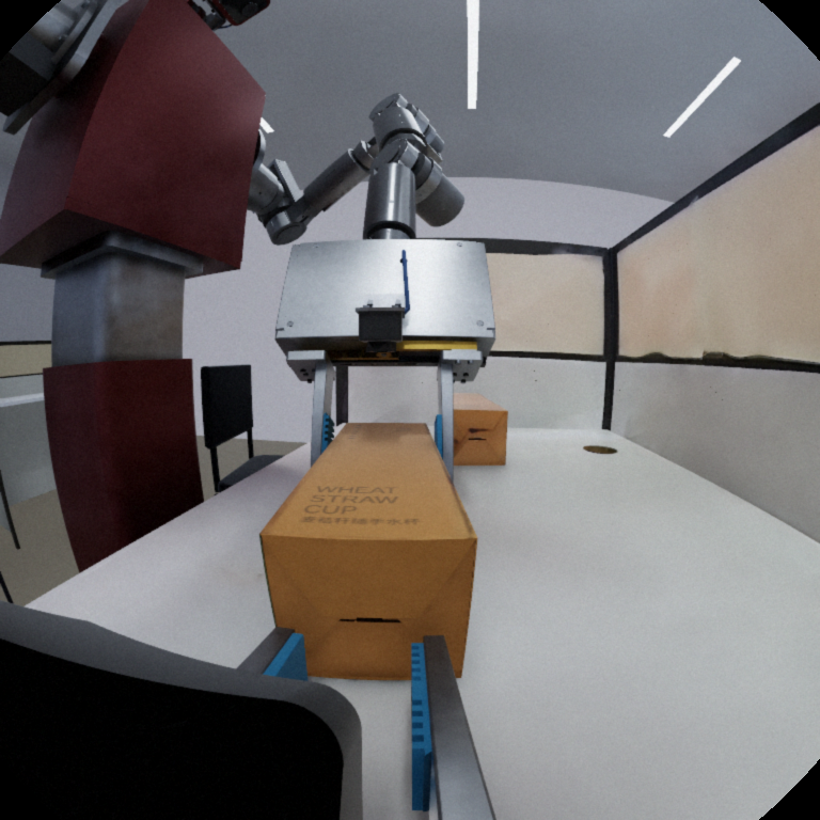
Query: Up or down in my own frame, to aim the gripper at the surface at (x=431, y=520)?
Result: Up.
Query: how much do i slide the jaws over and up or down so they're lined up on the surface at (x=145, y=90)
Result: 224 mm left, 373 mm up.
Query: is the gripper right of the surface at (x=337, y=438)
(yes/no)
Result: Yes.
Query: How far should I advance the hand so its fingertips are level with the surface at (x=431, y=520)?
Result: ~24 mm.
